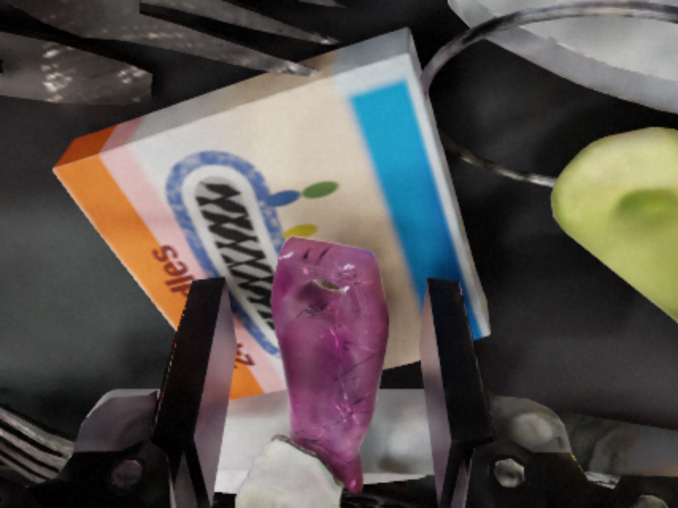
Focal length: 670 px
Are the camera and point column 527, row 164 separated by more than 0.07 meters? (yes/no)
Yes.
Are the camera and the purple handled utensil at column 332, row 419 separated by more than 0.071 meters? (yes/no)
Yes.
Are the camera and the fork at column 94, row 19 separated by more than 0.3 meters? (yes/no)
No.
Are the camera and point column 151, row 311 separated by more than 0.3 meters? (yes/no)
No.
